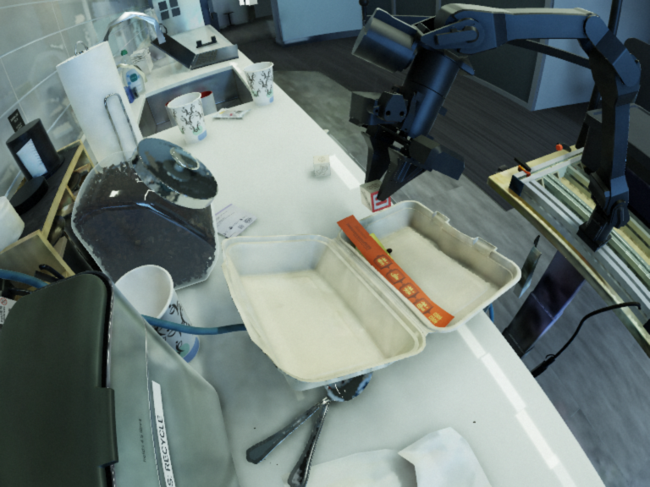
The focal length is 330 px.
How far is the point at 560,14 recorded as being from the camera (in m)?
0.257

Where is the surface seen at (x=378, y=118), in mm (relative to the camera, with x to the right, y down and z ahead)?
(60, -139, 347)

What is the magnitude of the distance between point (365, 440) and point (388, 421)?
32 mm

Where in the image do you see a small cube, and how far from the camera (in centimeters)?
(366, 189), 42.7 centimeters

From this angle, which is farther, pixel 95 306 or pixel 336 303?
pixel 336 303

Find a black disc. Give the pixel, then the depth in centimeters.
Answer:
[22, 195], 31.9 centimeters

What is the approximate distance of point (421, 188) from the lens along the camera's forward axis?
6.355ft

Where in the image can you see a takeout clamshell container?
[282, 293]

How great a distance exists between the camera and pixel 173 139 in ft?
2.659

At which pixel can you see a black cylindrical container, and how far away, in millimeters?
(55, 162), 382 millimeters

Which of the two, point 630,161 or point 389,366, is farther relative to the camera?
point 630,161

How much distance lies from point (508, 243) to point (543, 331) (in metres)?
0.954

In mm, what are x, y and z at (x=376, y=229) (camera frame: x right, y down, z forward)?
(77, -21, 490)

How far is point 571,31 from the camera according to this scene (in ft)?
0.880

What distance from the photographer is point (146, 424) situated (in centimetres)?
16.5

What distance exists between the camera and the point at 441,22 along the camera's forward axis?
0.307 meters

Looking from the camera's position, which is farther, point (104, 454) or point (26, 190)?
point (26, 190)

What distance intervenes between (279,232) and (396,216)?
0.185 metres

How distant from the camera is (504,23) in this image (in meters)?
0.283

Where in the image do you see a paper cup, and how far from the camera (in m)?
(259,73), 0.809 m

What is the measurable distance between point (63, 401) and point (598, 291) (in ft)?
2.693

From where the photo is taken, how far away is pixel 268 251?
42.9cm
